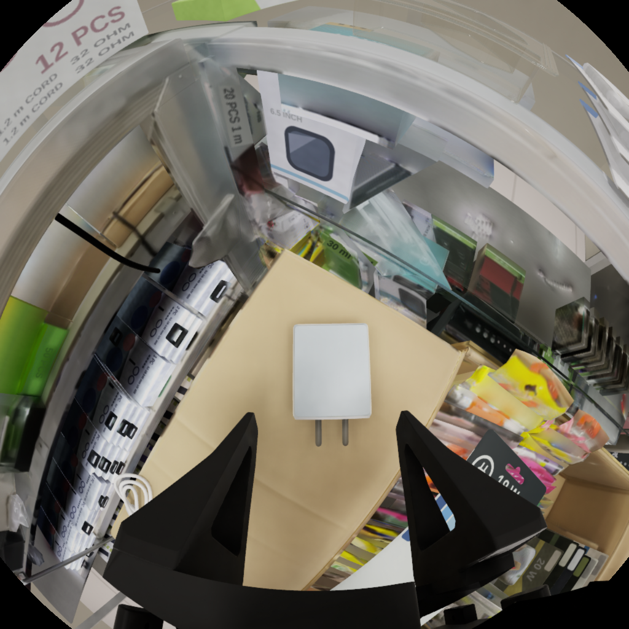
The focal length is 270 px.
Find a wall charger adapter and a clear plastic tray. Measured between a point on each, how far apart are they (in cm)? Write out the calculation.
Wall charger adapter: at (341, 361), depth ≈ 15.8 cm
Clear plastic tray: at (413, 21), depth ≈ 6.8 cm
Offset in the image plane ≈ 16.7 cm
Depth offset = 15.8 - 6.8 = 9.0 cm
Total distance = √(offset in the image plane² + depth offset²) = √(16.7² + 9.0²) = 19.0 cm
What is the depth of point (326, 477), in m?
0.16
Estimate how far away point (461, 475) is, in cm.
6.4
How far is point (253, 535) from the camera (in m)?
0.15
